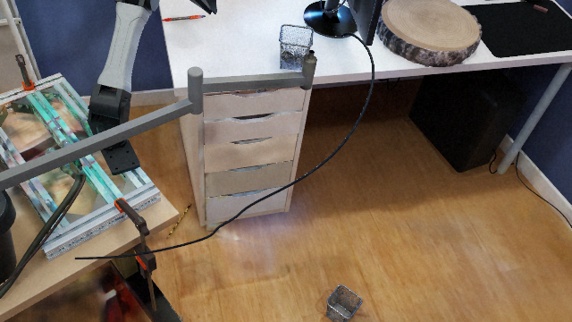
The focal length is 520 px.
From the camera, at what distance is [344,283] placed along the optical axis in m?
1.95

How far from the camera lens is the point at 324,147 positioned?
2416 millimetres

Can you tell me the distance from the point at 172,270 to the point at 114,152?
31.03 inches

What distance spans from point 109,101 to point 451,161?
1689mm

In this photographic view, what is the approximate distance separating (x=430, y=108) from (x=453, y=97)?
0.17 m

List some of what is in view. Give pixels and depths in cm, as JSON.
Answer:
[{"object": "desk drawer", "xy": [213, 127], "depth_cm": 164.4}, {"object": "gray pen holder", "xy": [288, 65], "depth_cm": 156.9}, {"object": "black box", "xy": [441, 105], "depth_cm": 236.5}]

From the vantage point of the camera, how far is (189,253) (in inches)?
77.42

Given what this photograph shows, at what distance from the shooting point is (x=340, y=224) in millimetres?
2132

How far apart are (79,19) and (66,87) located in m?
0.80

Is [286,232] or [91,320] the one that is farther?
[286,232]

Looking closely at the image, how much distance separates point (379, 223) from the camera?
2161 mm

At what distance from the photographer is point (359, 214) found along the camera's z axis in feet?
7.15

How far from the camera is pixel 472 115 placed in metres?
2.21

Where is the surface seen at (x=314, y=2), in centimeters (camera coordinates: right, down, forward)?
(10.0, -56.6, 186.2)

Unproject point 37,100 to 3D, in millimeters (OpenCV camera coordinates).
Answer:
(-648, -158, 1364)

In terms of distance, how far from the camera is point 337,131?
8.178 ft

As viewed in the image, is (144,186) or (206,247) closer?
(144,186)

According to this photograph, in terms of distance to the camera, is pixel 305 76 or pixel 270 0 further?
pixel 270 0
